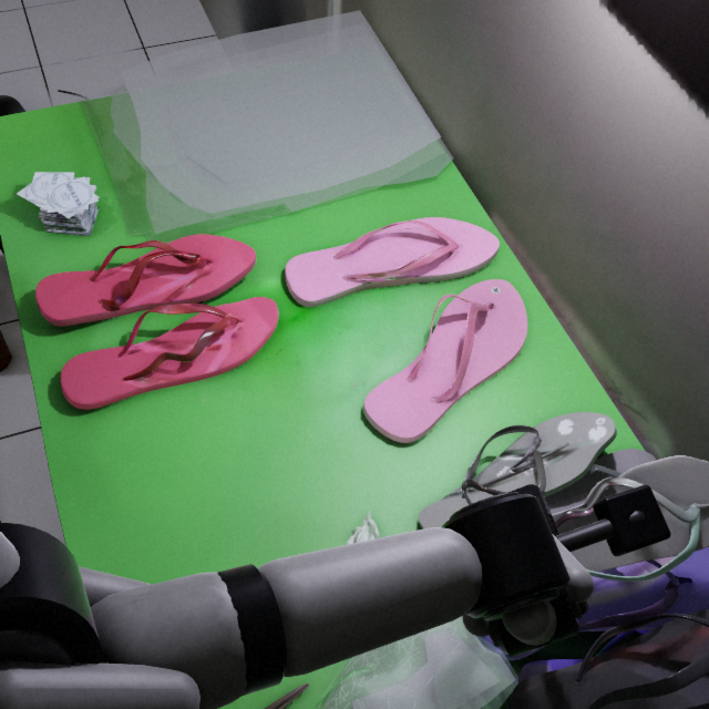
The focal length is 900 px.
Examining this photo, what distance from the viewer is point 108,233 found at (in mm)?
1076

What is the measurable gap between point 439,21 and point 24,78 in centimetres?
150.4

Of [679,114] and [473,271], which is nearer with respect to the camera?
[679,114]

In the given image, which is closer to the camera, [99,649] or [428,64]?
[99,649]

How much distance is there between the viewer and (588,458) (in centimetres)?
87.0

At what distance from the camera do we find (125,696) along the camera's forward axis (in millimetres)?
399

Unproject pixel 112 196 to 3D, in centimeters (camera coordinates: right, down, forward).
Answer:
(-30.0, -19.5, 111.4)

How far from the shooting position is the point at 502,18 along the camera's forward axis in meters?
0.97

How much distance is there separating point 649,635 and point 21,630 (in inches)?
22.33

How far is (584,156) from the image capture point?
0.89 m

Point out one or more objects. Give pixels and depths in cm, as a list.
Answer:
- paper tags [62,194]: 106.5 cm
- pink flip flop [69,297]: 98.2 cm

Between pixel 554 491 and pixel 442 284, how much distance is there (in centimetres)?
30.0

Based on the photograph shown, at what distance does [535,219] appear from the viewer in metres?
1.02

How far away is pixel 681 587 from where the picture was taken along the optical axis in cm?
82.2

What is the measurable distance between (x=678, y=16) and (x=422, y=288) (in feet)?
1.41

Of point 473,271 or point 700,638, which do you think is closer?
point 700,638

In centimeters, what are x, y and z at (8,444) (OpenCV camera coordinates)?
(-62.7, 16.3, 162.8)

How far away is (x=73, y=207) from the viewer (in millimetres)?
1053
